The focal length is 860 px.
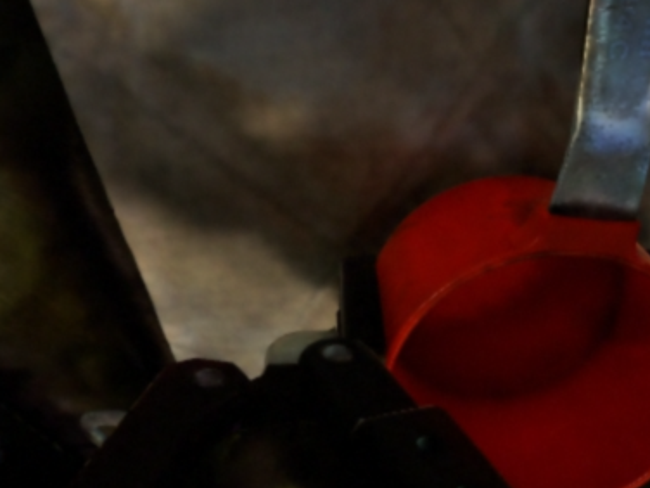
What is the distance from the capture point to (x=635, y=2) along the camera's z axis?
0.115 meters

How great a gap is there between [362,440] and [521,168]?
74 millimetres

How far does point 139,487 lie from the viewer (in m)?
0.098

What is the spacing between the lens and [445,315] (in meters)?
0.168

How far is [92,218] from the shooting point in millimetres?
176

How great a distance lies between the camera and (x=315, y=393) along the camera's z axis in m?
0.118

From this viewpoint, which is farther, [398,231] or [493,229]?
[398,231]

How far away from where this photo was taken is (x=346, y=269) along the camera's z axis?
0.523 feet

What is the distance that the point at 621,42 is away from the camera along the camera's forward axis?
4.59 inches

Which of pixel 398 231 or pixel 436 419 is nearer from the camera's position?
pixel 436 419

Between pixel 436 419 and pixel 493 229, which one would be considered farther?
pixel 493 229

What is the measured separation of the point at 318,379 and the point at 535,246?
0.037m

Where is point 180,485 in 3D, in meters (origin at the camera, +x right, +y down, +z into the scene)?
(-0.018, 0.029, 0.104)

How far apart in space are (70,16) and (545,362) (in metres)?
0.111

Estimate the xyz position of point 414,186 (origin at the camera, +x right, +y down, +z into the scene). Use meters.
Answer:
(0.017, -0.011, 0.162)

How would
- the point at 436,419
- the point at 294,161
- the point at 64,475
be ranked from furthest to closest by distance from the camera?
1. the point at 64,475
2. the point at 294,161
3. the point at 436,419

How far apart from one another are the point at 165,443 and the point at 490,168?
82 millimetres

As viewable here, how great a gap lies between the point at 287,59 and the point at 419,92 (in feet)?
0.075

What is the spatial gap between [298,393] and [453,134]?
5.6cm

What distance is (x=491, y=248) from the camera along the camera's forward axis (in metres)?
0.130

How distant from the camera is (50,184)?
0.170m

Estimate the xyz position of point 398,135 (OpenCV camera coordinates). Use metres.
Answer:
(0.013, -0.019, 0.152)

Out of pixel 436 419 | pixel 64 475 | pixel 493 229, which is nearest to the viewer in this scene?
pixel 436 419
